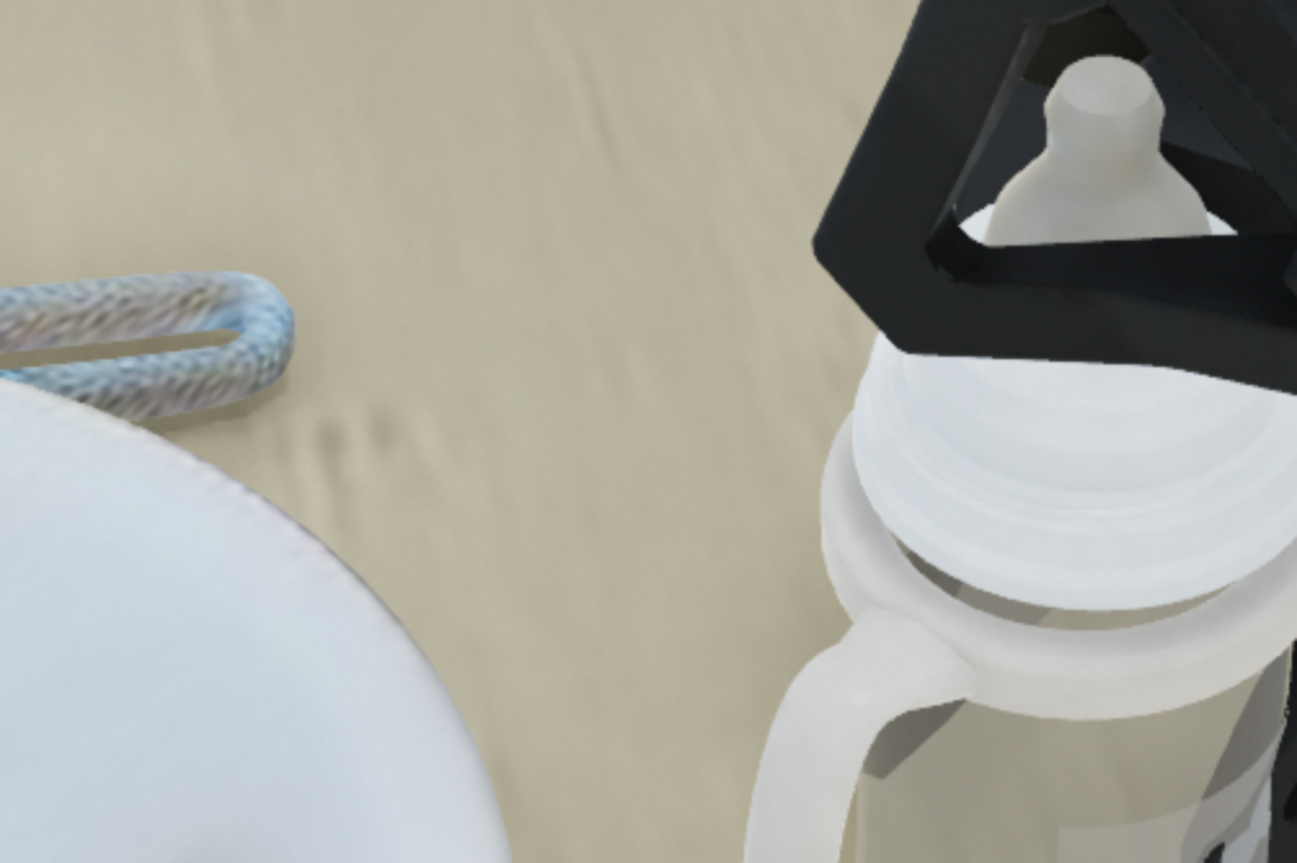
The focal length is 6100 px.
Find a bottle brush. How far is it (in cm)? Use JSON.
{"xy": [55, 321], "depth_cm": 79.6}
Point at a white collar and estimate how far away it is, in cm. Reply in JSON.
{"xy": [1262, 494], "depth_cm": 63.8}
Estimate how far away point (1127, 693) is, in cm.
64.0
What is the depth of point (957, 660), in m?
0.641
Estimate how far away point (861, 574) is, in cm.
64.9
